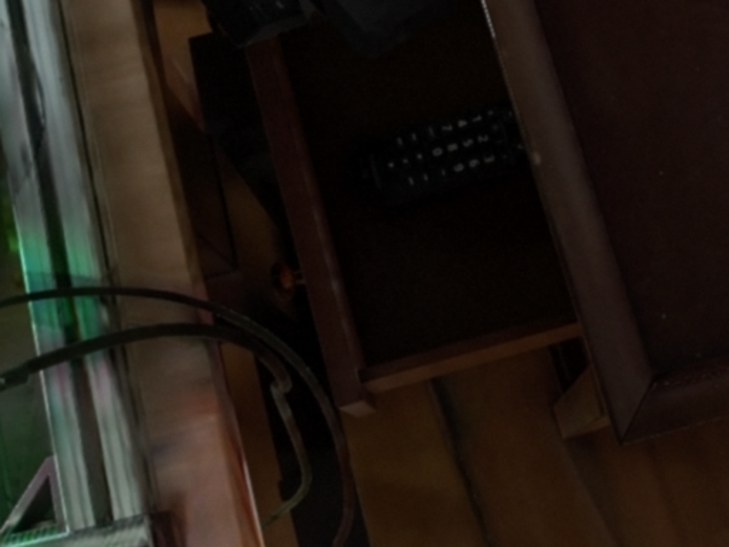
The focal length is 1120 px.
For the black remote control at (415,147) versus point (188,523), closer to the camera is point (188,523).
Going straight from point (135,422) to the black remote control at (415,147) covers two hundred eighty-four millimetres.
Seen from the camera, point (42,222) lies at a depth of five hundred sixty-two millimetres.
